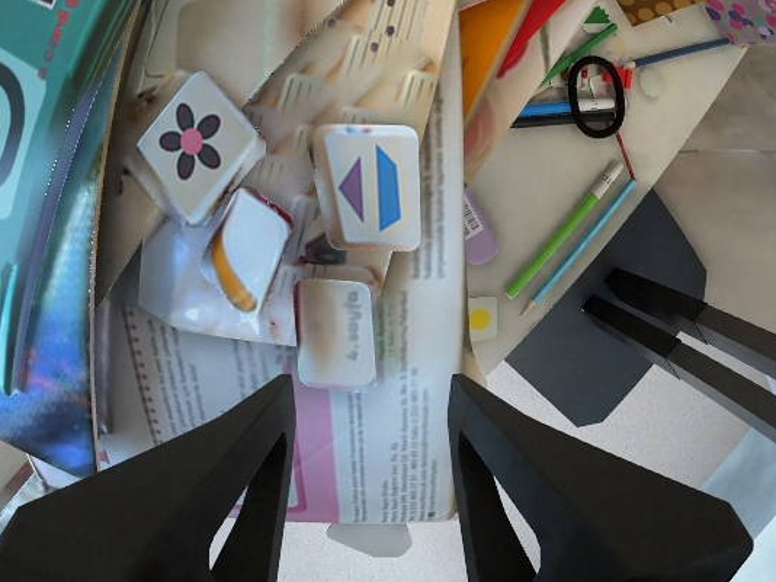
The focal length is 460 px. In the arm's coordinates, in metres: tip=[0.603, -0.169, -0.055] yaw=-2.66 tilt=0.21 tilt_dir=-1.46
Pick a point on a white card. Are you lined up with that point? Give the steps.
White card: at (326, 320)
Going straight down, the gripper lands at: (363, 350)
Error right in the image ≈ -0.011 m
Error up in the image ≈ 0.009 m
Image right, in the arm's axes = (cos(yaw), sin(yaw)) = (cos(-2.66), sin(-2.66)) = (-0.886, -0.463)
Image up, in the arm's axes = (-sin(yaw), cos(yaw)) = (0.463, -0.886)
Move = error right · image right + error up · image up = -0.011 · (-0.886, -0.463) + 0.009 · (0.463, -0.886) = (0.014, -0.003) m
Target = tip + move = (0.603, -0.169) + (0.014, -0.003) = (0.617, -0.172) m
Distance to move = √(0.014² + (-0.003)²) = 0.014 m
Lined up (within 0.02 m)? 0.014 < 0.02, so yes
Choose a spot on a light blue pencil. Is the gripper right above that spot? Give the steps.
Light blue pencil: at (615, 202)
Going straight down, the gripper lands at: (363, 350)
Error right in the image ≈ 0.233 m
Error up in the image ≈ 0.036 m
Image right, in the arm's axes = (cos(yaw), sin(yaw)) = (cos(-2.66), sin(-2.66)) = (-0.886, -0.463)
Image up, in the arm's axes = (-sin(yaw), cos(yaw)) = (0.463, -0.886)
Move = error right · image right + error up · image up = 0.233 · (-0.886, -0.463) + 0.036 · (0.463, -0.886) = (-0.190, -0.140) m
Target = tip + move = (0.603, -0.169) + (-0.190, -0.140) = (0.413, -0.309) m
Distance to move = √((-0.190)² + (-0.140)²) = 0.236 m
Lined up (within 0.02 m)? 0.236 ≥ 0.02, so no
